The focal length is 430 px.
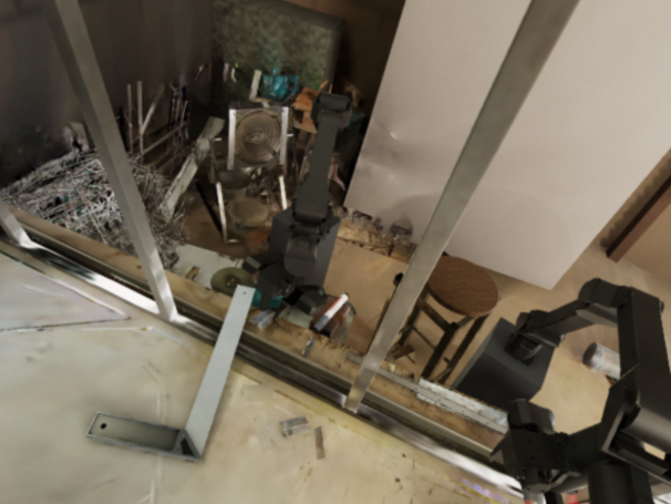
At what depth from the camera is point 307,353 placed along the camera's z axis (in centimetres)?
89.3

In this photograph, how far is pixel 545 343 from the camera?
3.020 ft

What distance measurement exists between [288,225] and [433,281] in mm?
717

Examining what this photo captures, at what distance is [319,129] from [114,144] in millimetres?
414

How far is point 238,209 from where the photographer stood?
2.10 meters

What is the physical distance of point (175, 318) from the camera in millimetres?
860

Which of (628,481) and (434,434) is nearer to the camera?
(628,481)

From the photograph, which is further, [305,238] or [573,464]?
[305,238]

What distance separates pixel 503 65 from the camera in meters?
0.27

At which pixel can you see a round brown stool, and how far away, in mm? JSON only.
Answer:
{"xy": [462, 287], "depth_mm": 1388}

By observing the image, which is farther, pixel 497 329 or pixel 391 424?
pixel 497 329

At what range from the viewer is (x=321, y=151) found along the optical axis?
2.729 feet

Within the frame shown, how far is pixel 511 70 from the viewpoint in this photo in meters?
0.27

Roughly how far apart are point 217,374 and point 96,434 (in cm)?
20.4

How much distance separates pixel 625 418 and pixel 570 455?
9.3 centimetres

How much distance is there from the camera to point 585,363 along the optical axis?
2016 mm

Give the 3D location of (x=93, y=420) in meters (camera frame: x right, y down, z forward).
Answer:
(-0.391, 0.271, 0.700)

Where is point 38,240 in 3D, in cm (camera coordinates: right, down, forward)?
(-64.1, -2.4, 92.6)
